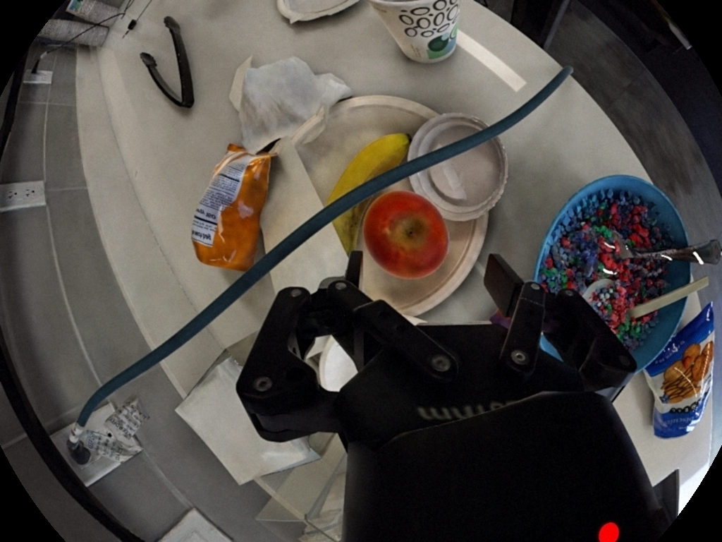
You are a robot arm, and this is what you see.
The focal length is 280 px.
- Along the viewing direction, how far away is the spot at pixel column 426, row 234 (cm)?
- 19.7 centimeters
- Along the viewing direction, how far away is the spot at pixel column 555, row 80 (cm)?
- 15.2 centimeters
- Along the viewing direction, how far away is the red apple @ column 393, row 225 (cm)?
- 19.6 centimeters
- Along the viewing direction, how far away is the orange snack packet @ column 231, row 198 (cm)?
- 25.2 centimeters
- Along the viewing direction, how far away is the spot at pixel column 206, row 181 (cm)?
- 34.4 centimeters
